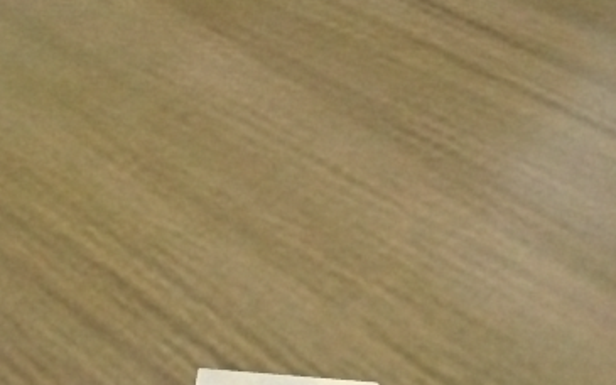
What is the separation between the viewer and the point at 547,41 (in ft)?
0.969

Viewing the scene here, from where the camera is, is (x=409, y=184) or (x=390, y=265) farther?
(x=409, y=184)

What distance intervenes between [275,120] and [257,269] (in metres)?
0.057

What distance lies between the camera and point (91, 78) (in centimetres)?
28.0

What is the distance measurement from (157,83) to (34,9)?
6.0 centimetres

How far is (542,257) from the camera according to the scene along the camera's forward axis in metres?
0.232

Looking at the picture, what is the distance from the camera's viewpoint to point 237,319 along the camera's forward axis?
0.217 metres

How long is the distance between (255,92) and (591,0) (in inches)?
4.80

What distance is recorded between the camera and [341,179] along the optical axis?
0.822ft

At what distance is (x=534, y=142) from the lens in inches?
10.30

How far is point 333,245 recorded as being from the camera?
0.234 metres

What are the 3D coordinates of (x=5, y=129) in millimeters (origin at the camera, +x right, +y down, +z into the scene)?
(-88, -18, 264)

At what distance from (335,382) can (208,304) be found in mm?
74

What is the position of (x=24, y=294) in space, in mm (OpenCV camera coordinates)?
(-70, 25, 221)

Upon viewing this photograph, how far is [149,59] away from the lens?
28.7 cm

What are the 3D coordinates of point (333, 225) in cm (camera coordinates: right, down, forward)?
(0.7, 0.9, 23.9)

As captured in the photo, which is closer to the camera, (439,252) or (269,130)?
(439,252)

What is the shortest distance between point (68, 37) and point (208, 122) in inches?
2.48

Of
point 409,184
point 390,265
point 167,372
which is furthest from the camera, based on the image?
point 409,184

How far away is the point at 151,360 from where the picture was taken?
0.683ft

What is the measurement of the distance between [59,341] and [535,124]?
14.8 centimetres

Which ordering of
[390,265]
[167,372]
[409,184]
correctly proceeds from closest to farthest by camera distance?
[167,372] → [390,265] → [409,184]
